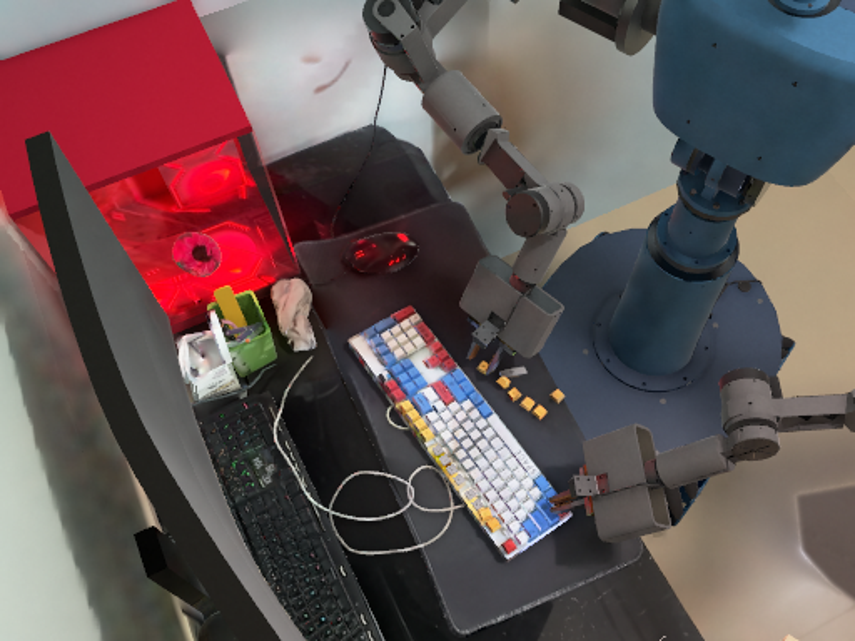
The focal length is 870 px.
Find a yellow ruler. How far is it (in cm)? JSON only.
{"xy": [232, 314], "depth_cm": 135.5}
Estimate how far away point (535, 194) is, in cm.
109.2
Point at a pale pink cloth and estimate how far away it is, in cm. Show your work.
Pixel: (294, 324)
Opposite edges: (290, 280), (295, 350)
Span in the image = sqrt((295 - 290)^2 + (350 - 280)^2) = 70 px
Real span ≈ 11.7 cm
Distance from the camera = focal length * real span / span in the image = 870 * 11.7 / 70 = 145.4 cm
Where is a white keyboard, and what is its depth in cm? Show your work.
Pixel: (430, 414)
Opposite edges: (381, 320), (540, 539)
Span in the image = sqrt((540 - 381)^2 + (539 - 320)^2) = 271 px
Real span ≈ 41.6 cm
Distance from the camera = focal length * real span / span in the image = 870 * 41.6 / 271 = 133.5 cm
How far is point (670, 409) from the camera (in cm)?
177.7
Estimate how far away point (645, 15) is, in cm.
115.5
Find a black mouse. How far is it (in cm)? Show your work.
Pixel: (373, 259)
Opposite edges: (347, 261), (418, 246)
Span in the image = sqrt((418 - 347)^2 + (261 - 246)^2) = 73 px
Real span ≈ 12.1 cm
Distance from the camera = focal length * real span / span in the image = 870 * 12.1 / 73 = 144.2 cm
